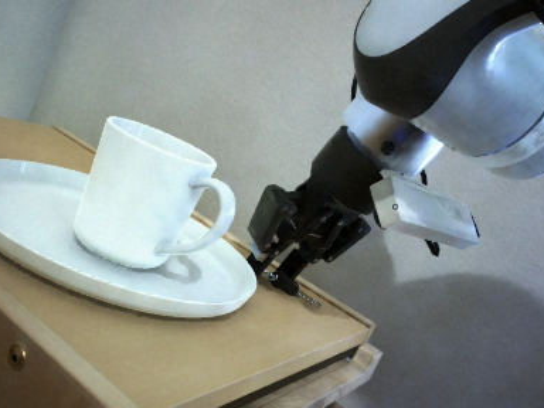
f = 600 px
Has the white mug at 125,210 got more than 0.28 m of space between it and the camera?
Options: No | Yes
Yes

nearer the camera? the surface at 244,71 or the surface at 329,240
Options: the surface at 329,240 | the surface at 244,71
the surface at 329,240

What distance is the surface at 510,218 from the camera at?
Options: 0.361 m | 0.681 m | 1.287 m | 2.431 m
0.681 m

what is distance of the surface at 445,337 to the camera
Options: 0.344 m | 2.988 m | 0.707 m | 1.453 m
0.707 m

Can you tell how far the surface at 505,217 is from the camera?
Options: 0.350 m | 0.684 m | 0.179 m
0.684 m

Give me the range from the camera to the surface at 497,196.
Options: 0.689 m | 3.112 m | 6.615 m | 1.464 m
0.689 m

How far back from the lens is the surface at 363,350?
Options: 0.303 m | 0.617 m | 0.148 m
0.617 m

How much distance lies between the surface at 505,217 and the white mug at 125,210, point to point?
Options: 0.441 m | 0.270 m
0.441 m

